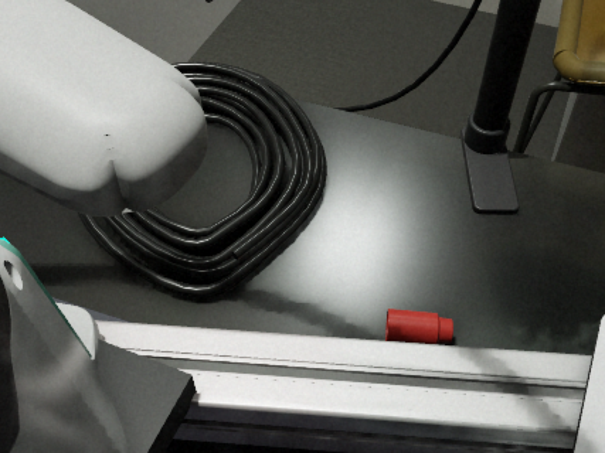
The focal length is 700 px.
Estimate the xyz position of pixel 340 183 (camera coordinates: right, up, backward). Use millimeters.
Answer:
(25, 28, -449)

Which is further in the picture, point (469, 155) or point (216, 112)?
point (216, 112)

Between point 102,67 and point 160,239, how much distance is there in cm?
10.3

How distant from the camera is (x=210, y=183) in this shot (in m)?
0.450

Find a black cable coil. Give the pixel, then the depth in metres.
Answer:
(259, 221), 0.405 metres

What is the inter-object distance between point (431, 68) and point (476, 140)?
0.056 m

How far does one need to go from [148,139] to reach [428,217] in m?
0.175

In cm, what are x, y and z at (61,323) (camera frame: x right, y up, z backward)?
(-8.8, -3.6, -25.8)

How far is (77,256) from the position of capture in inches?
16.24

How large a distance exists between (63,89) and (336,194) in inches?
6.78

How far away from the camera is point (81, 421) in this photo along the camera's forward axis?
0.238 meters

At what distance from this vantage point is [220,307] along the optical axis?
38.8 centimetres

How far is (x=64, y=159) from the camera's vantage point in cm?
36.8

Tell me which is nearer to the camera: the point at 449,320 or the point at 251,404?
the point at 251,404

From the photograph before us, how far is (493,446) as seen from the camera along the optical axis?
0.999 ft

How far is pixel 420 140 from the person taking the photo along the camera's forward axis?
1.554 feet

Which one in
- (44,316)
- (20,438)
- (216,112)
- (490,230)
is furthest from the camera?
(216,112)

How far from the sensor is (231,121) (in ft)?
1.570
